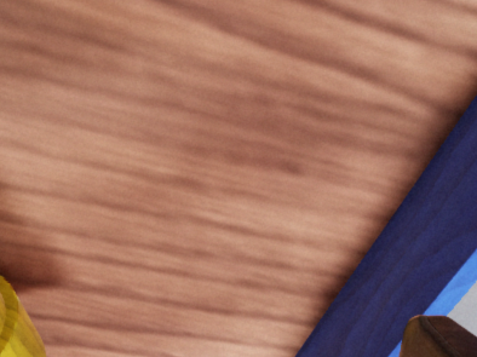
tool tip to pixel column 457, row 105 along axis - 0.058 m.
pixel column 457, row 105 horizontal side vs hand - Right.
